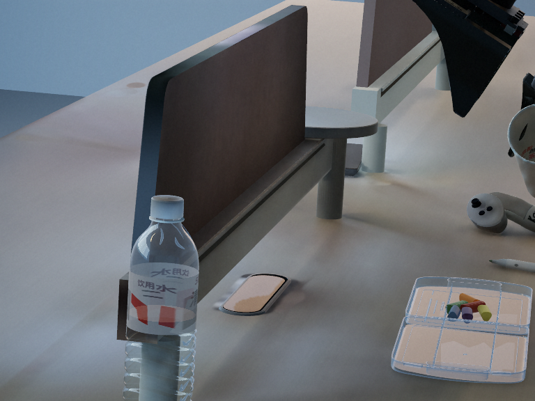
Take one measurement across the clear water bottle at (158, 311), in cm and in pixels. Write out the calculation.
Actual span ≈ 6.4 cm
Endpoints: (127, 310), (196, 313)
Apparent span = √((196 - 127)² + (313 - 310)²) = 69 px
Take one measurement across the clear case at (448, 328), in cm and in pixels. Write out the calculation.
Actual span ≈ 14.4 cm
Endpoints: (401, 324), (528, 335)
Apparent span = √((528 - 401)² + (335 - 324)²) = 127 px
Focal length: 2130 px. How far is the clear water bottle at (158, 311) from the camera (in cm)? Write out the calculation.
Distance from the camera = focal length × actual span / apparent span = 2130 × 6.4 / 69 = 197.6 cm
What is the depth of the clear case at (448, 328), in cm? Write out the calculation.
Distance from the camera = focal length × actual span / apparent span = 2130 × 14.4 / 127 = 241.5 cm
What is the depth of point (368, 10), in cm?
337.7
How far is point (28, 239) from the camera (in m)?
2.754
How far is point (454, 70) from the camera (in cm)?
196.6
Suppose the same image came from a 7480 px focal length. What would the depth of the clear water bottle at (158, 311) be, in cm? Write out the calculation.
Distance from the camera = focal length × actual span / apparent span = 7480 × 6.4 / 69 = 693.8 cm
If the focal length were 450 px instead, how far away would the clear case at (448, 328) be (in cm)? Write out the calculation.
Distance from the camera = focal length × actual span / apparent span = 450 × 14.4 / 127 = 51.0 cm
